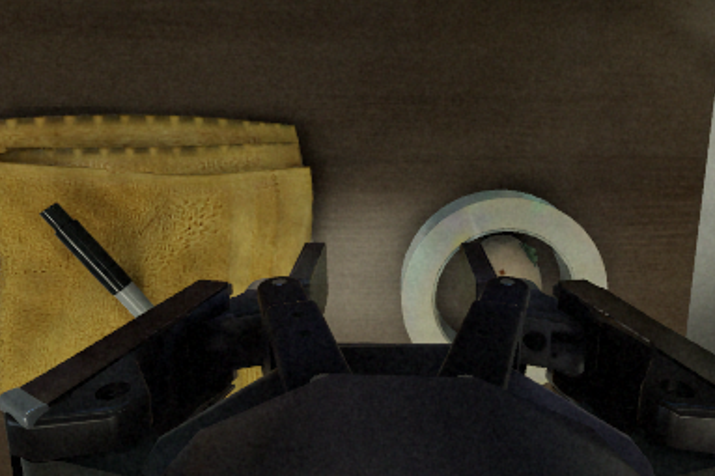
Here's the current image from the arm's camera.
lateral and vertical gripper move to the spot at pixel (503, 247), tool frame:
2.3 inches to the right; 0.9 inches down.
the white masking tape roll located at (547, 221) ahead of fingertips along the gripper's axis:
3.5 inches.
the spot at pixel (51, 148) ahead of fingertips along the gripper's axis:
3.9 inches.
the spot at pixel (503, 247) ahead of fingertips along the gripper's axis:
3.4 inches.
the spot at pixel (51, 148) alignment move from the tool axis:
7.3 inches to the left; 1.2 inches up.
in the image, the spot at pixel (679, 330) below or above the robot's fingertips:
Below.
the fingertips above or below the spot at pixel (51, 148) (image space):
Below.
